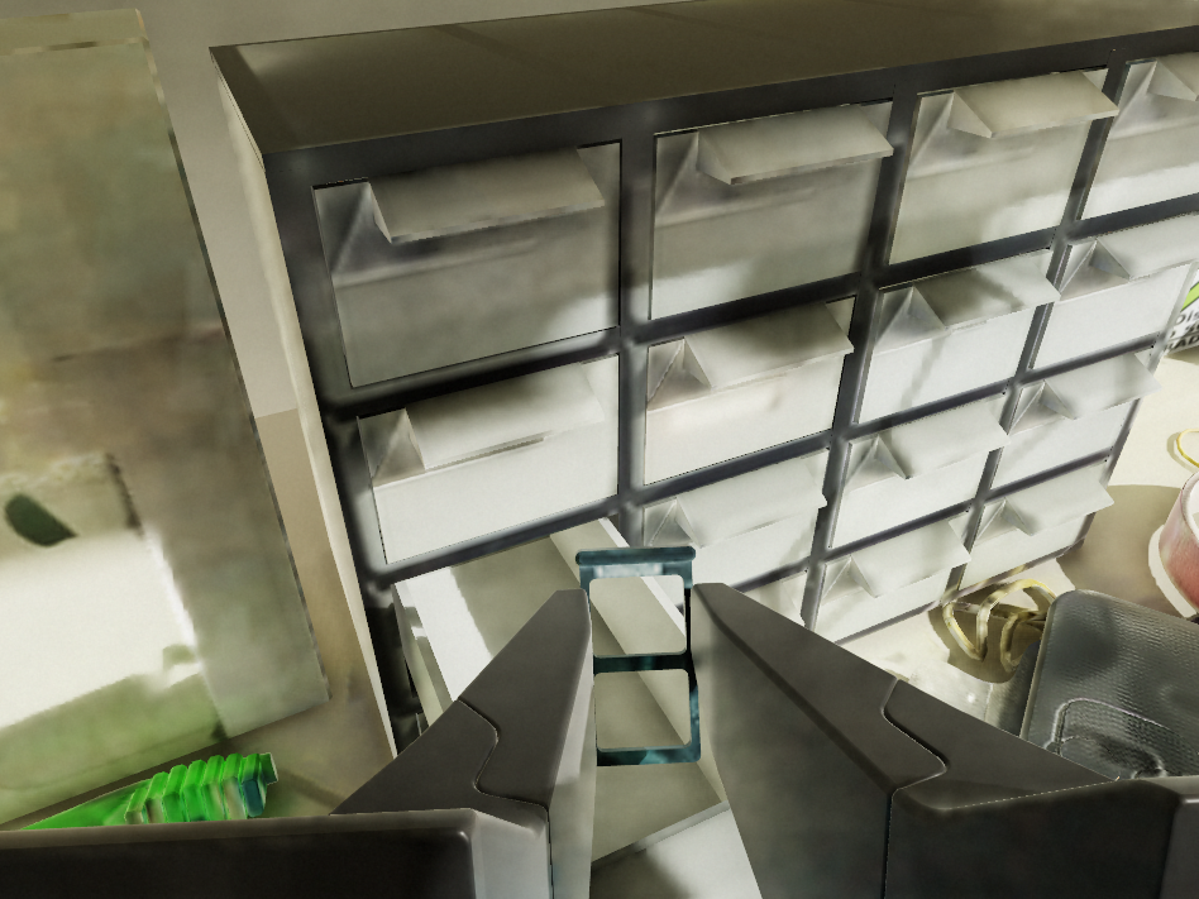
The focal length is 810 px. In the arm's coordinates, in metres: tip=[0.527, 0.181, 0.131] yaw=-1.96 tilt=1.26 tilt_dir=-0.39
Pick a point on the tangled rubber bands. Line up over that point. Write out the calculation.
Tangled rubber bands: at (983, 615)
Where the gripper would land: (623, 841)
Error right in the picture: about 0.107 m
Error up in the picture: about 0.081 m
Picture right, in the arm's axes = (cos(yaw), sin(yaw)) = (cos(-1.96), sin(-1.96)) = (-0.379, -0.925)
Picture up, in the arm's axes = (-sin(yaw), cos(yaw)) = (0.925, -0.379)
Move = error right * picture right + error up * picture up = 0.107 * (-0.379, -0.925) + 0.081 * (0.925, -0.379) = (0.034, -0.130) m
Goal = tip + move = (0.527, 0.181) + (0.034, -0.130) = (0.561, 0.051) m
Length of the move = sqrt(0.034^2 + (-0.130)^2) = 0.134 m
Lined up to begin with (within 0.02 m)? 0.134 >= 0.02, so no
